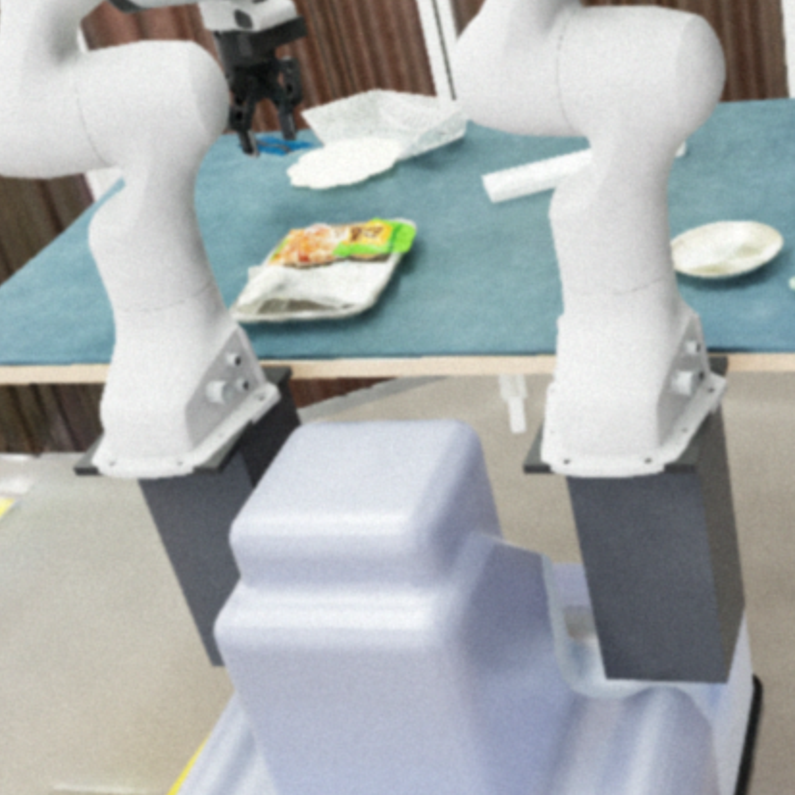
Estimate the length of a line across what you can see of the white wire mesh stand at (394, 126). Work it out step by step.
Real size ~ 24.3 cm
Edge pixels: (302, 114), (463, 135)
Apparent size = sqrt((463 - 302)**2 + (135 - 114)**2) = 162 px
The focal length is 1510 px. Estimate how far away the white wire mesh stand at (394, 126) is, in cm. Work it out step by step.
Distance from the camera = focal length * real size / apparent size = 1510 * 24.3 / 162 = 226.5 cm
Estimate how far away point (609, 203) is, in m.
1.362
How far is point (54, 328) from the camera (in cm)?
190.4
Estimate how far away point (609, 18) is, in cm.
129.1
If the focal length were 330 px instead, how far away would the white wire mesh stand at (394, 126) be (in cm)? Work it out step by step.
Distance from the camera = focal length * real size / apparent size = 330 * 24.3 / 162 = 49.5 cm
